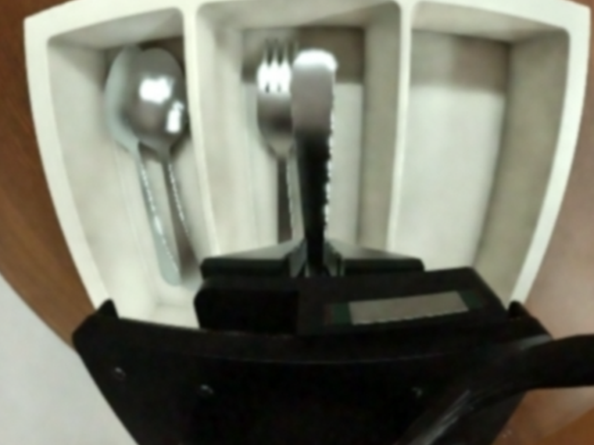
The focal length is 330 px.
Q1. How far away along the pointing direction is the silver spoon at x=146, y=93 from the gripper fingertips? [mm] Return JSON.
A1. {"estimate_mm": 42}

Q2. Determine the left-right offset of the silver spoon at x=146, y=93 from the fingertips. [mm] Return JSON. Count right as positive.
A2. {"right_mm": -102}

